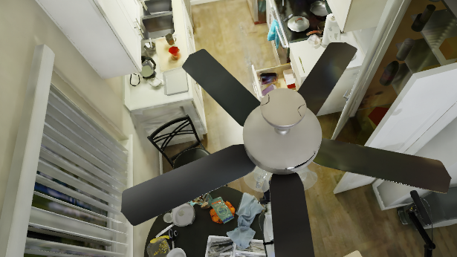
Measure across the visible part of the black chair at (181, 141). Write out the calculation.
True size: about 41.1 cm
Endpoints: (161, 153), (196, 133)
Size in the image = sqrt((196 - 161)^2 + (153 - 133)^2) = 40 px
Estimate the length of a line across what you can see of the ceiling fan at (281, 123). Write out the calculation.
True size: about 30.4 cm
Endpoints: (280, 88), (283, 174)
Size in the image = sqrt((283 - 280)^2 + (174 - 88)^2) = 86 px
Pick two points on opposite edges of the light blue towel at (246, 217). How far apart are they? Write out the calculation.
True size: about 42.8 cm
Endpoints: (236, 244), (255, 198)
Size in the image = sqrt((255 - 236)^2 + (244 - 198)^2) = 50 px
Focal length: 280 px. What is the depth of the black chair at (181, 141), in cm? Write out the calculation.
Depth = focal length * true size / size in the image = 280 * 41.1 / 40 = 287.7 cm
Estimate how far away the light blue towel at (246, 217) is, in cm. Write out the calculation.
Depth = focal length * true size / size in the image = 280 * 42.8 / 50 = 239.7 cm
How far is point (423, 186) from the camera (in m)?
1.031
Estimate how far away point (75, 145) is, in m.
1.830
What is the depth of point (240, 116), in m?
1.198
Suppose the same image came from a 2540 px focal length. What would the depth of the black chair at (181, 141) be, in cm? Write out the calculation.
Depth = focal length * true size / size in the image = 2540 * 41.1 / 40 = 2609.8 cm
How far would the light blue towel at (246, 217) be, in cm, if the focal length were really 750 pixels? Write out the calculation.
Depth = focal length * true size / size in the image = 750 * 42.8 / 50 = 642.0 cm
